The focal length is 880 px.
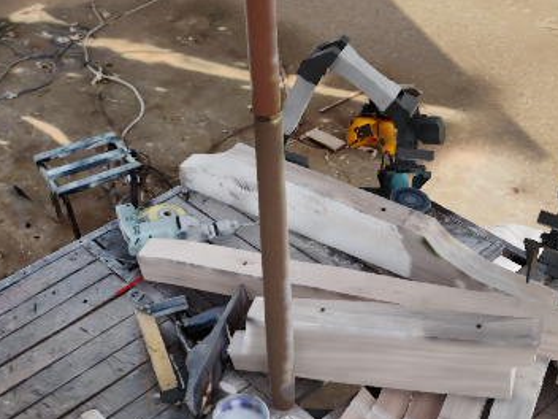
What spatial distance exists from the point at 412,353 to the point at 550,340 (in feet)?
0.92

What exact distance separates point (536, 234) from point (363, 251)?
3.338ft

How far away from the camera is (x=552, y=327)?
177.7 centimetres

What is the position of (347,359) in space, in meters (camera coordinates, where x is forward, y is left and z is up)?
(1.808, -0.141, -0.306)

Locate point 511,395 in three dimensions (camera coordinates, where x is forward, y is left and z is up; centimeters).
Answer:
(174.6, -45.2, -36.4)

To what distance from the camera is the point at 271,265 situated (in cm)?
163.0

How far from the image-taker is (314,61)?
2.26 metres

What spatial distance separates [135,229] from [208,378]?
527 mm

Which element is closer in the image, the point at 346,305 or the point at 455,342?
the point at 455,342

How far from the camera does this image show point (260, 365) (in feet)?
6.26

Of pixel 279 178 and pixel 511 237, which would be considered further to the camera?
pixel 511 237

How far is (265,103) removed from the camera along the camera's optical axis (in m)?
1.44

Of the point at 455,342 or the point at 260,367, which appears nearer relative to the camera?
the point at 455,342

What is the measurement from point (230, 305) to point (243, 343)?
0.13 metres

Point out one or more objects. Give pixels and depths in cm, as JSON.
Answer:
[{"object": "electric drill", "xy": [140, 232], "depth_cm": 222.8}]

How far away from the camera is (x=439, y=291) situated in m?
1.90

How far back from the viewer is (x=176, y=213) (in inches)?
93.62

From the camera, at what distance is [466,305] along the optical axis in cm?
185.4
